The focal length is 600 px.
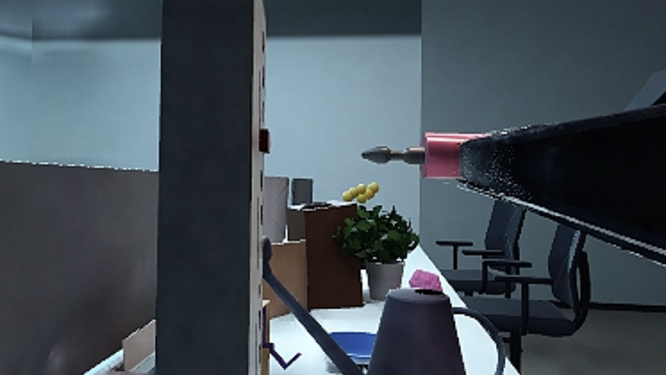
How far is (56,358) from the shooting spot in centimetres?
82.2

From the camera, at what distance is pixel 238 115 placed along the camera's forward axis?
115mm

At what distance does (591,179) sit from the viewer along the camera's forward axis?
152mm

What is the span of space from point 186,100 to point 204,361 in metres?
0.05

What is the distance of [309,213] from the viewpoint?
5.019ft

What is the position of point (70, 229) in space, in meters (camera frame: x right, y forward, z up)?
(-0.383, 0.848, -0.061)

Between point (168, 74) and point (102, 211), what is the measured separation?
2.981 feet

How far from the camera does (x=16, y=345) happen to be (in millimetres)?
724

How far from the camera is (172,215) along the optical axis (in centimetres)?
11.4

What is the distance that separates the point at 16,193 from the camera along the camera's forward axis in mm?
711

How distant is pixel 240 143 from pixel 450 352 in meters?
0.75

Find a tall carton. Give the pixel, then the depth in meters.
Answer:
(333, 275), 1.549 meters

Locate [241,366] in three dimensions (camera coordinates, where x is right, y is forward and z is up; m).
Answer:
(-0.018, 0.115, -0.034)

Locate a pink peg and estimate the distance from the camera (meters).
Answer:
(429,161), 0.154 meters

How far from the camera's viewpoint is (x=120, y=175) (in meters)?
1.02

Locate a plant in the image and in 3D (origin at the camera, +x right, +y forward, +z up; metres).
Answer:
[393, 241], at (0.163, 1.704, -0.150)
